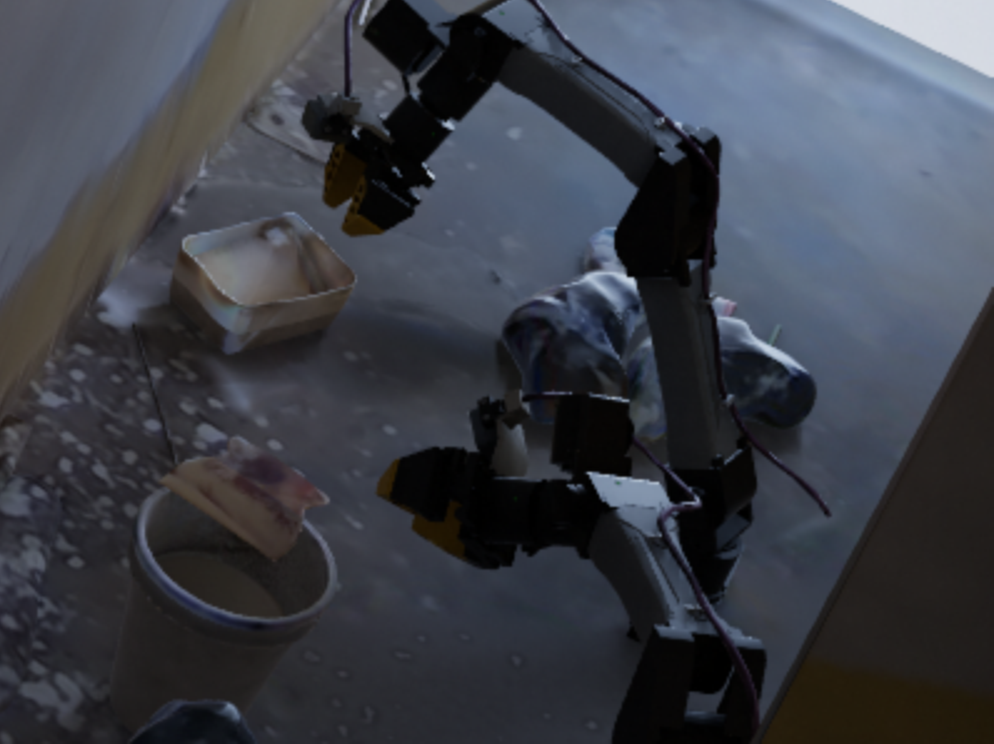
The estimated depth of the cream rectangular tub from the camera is 400 centimeters.
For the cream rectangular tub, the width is 18 centimeters.
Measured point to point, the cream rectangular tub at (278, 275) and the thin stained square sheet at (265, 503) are 59 centimeters apart.
